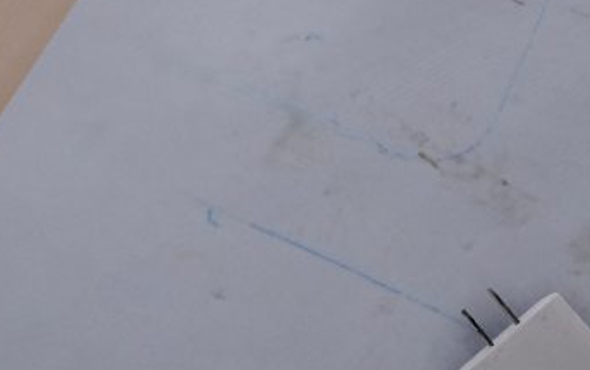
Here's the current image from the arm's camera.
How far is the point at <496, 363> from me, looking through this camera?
19.6 cm
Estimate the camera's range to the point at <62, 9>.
32.0 cm
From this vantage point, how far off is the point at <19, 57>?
31.6 cm
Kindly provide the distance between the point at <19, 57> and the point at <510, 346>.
27.1 cm
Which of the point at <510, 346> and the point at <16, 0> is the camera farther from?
The point at <16, 0>
